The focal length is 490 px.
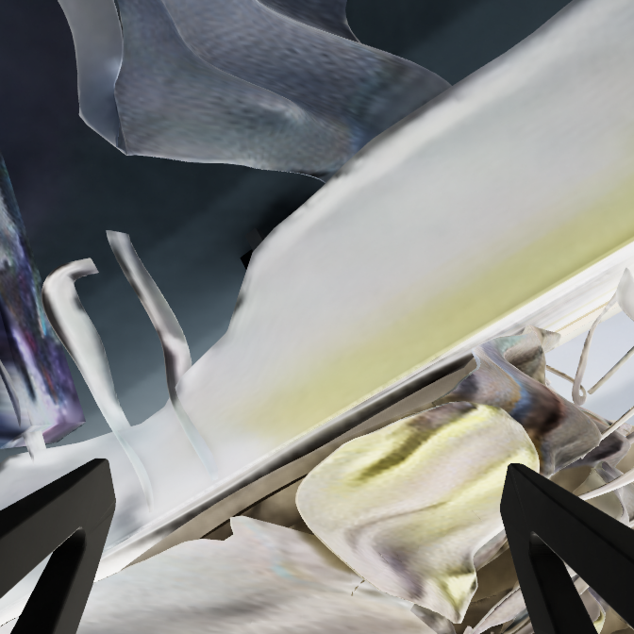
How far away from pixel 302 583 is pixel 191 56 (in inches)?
15.44

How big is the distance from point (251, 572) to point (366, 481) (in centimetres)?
10.6

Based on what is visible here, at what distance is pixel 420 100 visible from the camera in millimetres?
342

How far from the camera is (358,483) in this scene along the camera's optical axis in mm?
321

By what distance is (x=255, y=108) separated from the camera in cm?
34.1

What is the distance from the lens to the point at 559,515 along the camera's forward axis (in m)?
0.089

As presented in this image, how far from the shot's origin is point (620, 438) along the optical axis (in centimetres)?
35.1

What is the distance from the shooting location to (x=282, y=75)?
1.253ft

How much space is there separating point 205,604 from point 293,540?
0.255ft

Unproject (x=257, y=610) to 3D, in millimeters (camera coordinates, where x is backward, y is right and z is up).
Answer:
(-333, -40, -194)

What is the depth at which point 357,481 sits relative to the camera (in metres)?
0.322

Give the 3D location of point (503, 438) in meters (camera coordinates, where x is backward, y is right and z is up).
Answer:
(-0.301, 0.112, -0.072)

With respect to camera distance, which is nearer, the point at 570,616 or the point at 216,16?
the point at 570,616

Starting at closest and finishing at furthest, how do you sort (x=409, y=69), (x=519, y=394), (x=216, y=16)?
(x=519, y=394) → (x=409, y=69) → (x=216, y=16)

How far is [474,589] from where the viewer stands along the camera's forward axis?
309 mm

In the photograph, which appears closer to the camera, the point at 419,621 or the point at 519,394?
the point at 419,621

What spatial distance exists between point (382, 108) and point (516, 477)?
302mm
